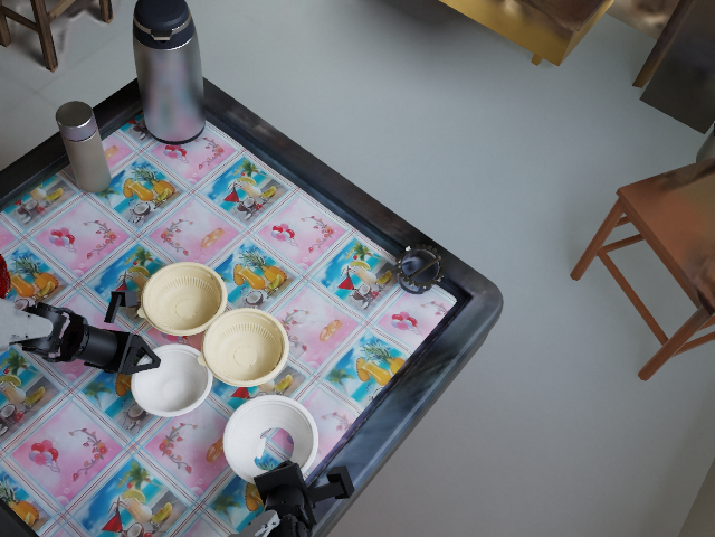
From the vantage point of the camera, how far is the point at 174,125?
157.4 cm

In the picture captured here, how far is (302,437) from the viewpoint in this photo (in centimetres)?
130.7

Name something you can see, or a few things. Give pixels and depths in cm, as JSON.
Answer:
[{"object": "cream bowl", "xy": [169, 302], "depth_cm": 143.4}, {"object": "white bowl", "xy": [296, 416], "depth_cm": 130.5}, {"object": "silver thermos jug", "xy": [172, 83], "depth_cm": 147.6}]

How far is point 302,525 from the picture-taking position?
1.056m

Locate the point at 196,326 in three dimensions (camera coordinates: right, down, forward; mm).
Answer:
(-296, 105, 1413)

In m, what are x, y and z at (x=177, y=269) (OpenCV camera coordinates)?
(-0.334, 0.001, 1.428)

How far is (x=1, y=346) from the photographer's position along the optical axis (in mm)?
1120

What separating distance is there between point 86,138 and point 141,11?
0.814ft

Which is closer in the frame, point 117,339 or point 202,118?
point 117,339

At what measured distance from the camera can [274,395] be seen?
1.301 meters

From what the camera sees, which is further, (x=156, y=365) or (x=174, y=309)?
(x=174, y=309)

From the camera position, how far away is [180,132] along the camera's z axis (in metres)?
1.594

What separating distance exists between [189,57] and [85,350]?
0.588m

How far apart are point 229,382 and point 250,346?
0.348 ft

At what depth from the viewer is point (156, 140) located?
1.627 metres

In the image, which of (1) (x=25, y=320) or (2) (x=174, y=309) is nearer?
(1) (x=25, y=320)

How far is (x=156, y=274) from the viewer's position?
1.408 m

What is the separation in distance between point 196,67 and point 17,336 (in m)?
0.632
